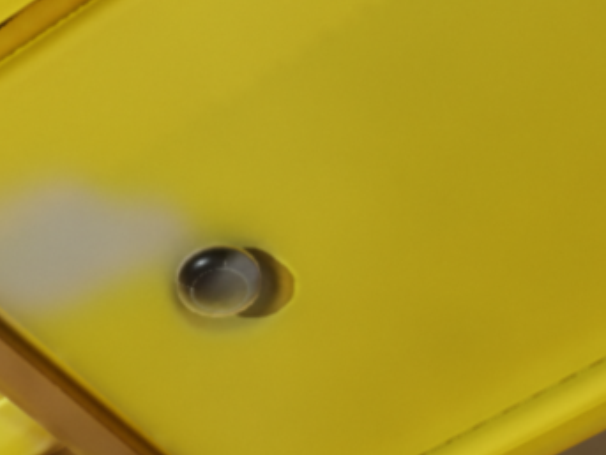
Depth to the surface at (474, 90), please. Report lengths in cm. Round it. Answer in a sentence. It's roughly 45 centimeters from the lens.
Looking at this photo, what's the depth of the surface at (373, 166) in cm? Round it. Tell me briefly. Somewhere near 47 centimeters.
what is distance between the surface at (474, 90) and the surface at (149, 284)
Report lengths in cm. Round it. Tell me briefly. ~11 centimeters
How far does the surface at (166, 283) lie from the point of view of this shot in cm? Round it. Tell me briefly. Estimated at 49 centimeters.
